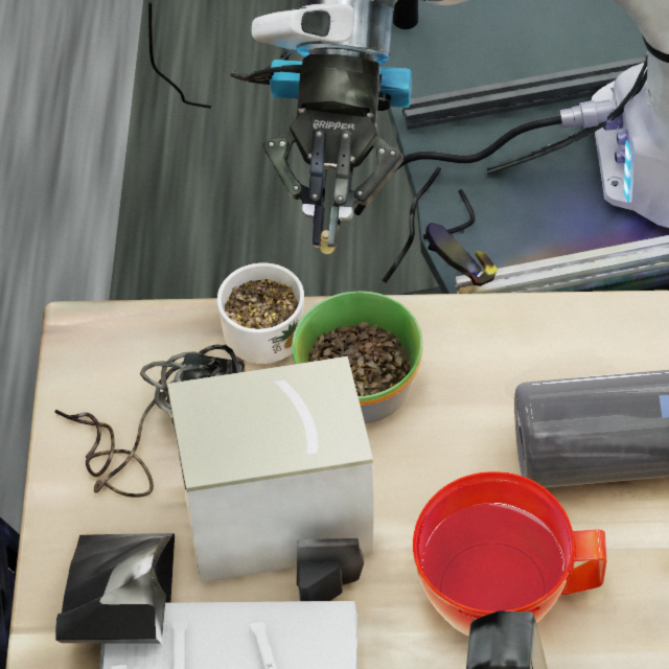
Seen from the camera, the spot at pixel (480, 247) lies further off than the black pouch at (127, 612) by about fifty-seven centimetres.
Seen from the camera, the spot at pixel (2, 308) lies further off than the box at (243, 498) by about one hundred fifty-five centimetres.
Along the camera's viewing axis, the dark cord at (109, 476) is two hundred eighteen centimetres out.
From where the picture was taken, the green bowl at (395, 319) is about two hundred twenty-three centimetres away.
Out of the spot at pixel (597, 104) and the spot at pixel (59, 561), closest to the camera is the spot at pixel (59, 561).
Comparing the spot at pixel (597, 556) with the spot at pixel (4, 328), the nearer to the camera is the spot at pixel (597, 556).
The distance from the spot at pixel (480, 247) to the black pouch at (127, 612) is seventy-three centimetres.
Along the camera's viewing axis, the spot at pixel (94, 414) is two hundred twenty-three centimetres out.
